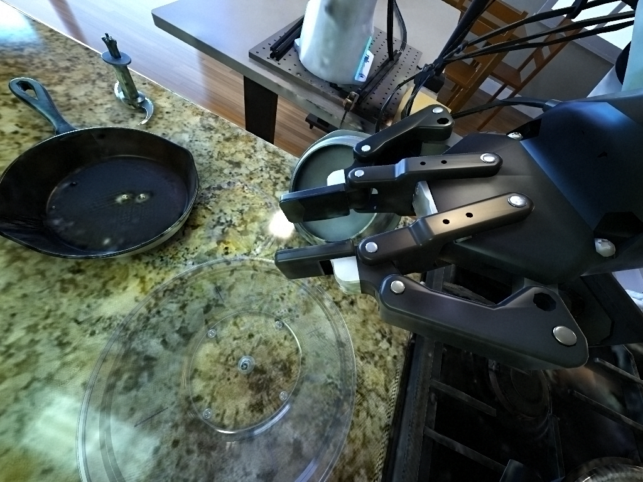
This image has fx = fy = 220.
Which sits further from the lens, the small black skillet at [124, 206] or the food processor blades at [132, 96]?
the food processor blades

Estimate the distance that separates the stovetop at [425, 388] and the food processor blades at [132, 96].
49.6 cm

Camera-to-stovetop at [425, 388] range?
22.8 cm

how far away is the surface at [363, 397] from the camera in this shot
22.6 cm

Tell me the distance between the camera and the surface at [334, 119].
47.9 cm

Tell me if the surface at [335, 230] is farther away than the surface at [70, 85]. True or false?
false

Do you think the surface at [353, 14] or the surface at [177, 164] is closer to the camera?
the surface at [177, 164]

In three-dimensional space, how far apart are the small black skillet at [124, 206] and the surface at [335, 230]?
23.1 cm

